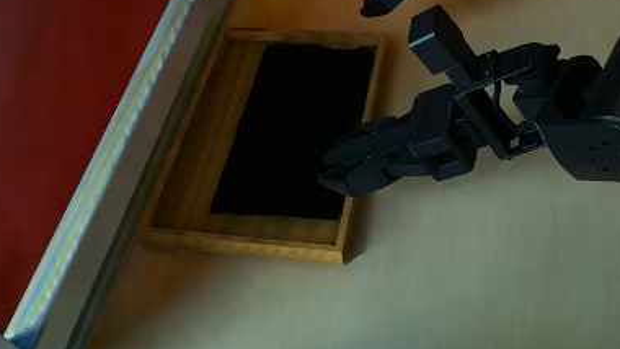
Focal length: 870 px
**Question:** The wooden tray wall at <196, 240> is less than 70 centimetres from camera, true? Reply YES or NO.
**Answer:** NO.

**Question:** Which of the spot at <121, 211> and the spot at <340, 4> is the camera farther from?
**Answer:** The spot at <340, 4>.

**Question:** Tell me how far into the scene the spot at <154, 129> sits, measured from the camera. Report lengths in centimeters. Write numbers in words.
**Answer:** One hundred twelve centimetres.

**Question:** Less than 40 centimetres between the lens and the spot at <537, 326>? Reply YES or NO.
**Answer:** NO.

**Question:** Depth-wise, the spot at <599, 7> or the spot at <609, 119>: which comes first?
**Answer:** The spot at <609, 119>.

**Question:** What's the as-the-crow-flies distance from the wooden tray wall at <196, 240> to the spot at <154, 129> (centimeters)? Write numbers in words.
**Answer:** Nineteen centimetres.

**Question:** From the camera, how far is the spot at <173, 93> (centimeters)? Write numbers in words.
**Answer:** One hundred seventeen centimetres.

